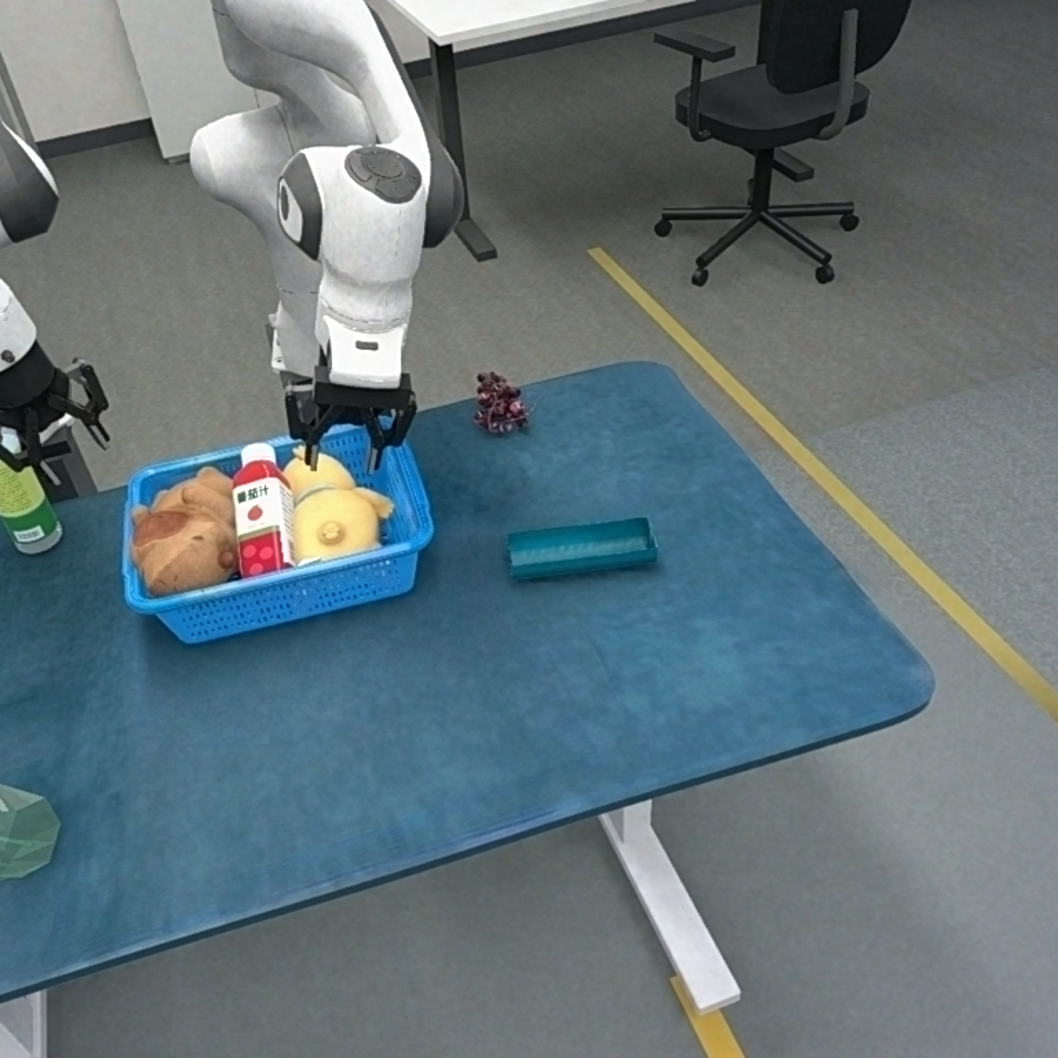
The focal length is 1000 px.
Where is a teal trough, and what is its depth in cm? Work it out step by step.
Position in the image: (576, 544)
Opposite edges: (508, 556), (655, 538)
Size in the image = √((655 − 508)² + (556 − 538)²) = 148 px
Real size ≈ 17.5 cm
Depth = focal length × real size ÷ size in the image = 1000 × 17.5 ÷ 148 = 118.2 cm
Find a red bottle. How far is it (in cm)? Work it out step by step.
Position in the image: (263, 517)
Opposite edges: (235, 521), (293, 515)
Size in the image = √((293 − 235)² + (521 − 515)²) = 58 px
Real size ≈ 6.6 cm
Depth = focal length × real size ÷ size in the image = 1000 × 6.6 ÷ 58 = 113.8 cm
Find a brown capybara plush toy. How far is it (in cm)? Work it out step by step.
Position in the image: (196, 537)
Opposite edges: (129, 544), (235, 521)
Size in the image = √((235 − 129)² + (544 − 521)²) = 108 px
Real size ≈ 12.1 cm
Depth = focal length × real size ÷ size in the image = 1000 × 12.1 ÷ 108 = 112.0 cm
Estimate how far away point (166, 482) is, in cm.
126.5
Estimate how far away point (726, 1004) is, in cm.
149.7
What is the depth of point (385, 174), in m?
0.856
